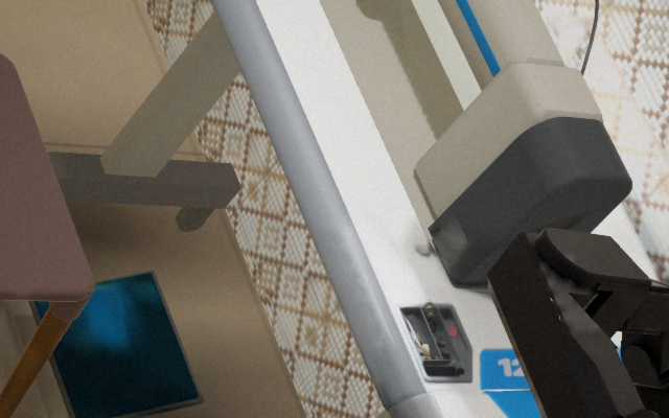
How far back from the lens is the spot at pixel 541,372?
A) 15.8 ft
B) 8.1 ft
C) 30.7 ft
D) 59.7 ft
Answer: B
How far back from the lens is the spot at pixel 40,166?
A) 106.7 ft
B) 10.8 ft
C) 23.1 ft
D) 49.7 ft
Answer: B
How far back from the lens is the spot at pixel 633,306?
A) 12.8 ft
B) 8.8 ft
Answer: B
How far back from the lens is the spot at pixel 7,109?
A) 10.9 ft
B) 17.9 ft
Answer: A
